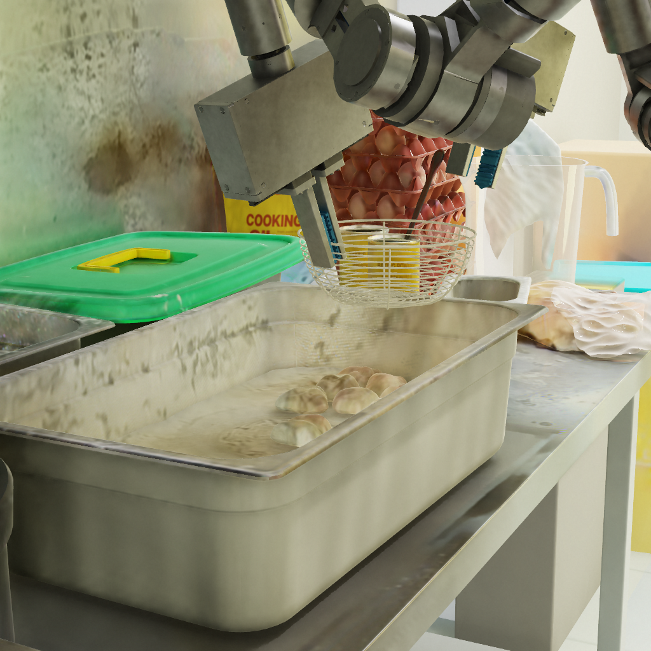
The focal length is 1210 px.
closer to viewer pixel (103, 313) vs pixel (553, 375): pixel (103, 313)
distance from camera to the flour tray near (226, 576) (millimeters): 816
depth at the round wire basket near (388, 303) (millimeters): 1067
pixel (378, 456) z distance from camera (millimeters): 927
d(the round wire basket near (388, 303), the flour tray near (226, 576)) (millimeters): 336
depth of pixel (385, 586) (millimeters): 917
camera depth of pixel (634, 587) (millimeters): 2788
